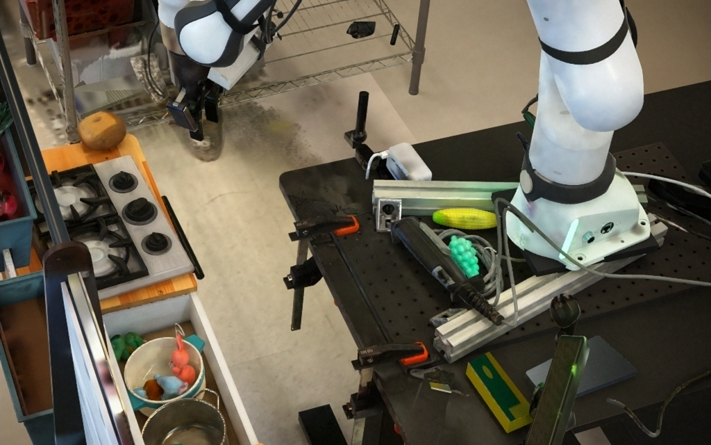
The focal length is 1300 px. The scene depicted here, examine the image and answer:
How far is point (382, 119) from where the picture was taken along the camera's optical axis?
10.884 feet

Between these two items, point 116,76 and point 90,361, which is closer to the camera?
point 90,361

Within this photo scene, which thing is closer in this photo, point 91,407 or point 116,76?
point 91,407

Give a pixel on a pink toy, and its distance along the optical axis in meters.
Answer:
(181, 355), 2.046 meters

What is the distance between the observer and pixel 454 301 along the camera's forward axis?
188.7cm

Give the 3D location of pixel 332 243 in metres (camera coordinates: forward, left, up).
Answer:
(2.005, 0.036, -0.033)

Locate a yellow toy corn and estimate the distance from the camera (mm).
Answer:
[469,222], 2008 mm

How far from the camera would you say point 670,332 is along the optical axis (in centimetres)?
192.6

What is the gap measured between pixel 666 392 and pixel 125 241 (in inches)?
35.21

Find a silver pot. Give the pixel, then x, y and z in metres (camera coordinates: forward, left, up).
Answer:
[208, 414], at (2.012, 0.228, -0.297)

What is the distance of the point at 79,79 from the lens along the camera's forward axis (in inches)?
121.37

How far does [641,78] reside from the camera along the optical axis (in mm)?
1672

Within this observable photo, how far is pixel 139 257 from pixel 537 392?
733mm

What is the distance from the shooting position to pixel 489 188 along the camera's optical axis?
6.690 ft

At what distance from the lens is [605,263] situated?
194.7 cm

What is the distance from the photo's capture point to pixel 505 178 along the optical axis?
2.135 m

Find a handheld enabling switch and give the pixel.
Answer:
(439, 264)

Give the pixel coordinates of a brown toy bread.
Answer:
(96, 138)

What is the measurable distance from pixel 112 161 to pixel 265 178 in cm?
87.1

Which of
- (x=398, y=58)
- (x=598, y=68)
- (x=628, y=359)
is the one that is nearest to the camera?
(x=598, y=68)

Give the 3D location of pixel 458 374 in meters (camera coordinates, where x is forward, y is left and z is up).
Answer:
(1.843, -0.146, -0.215)

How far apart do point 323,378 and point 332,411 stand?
120mm

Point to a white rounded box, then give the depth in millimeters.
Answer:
(408, 164), 2069 millimeters
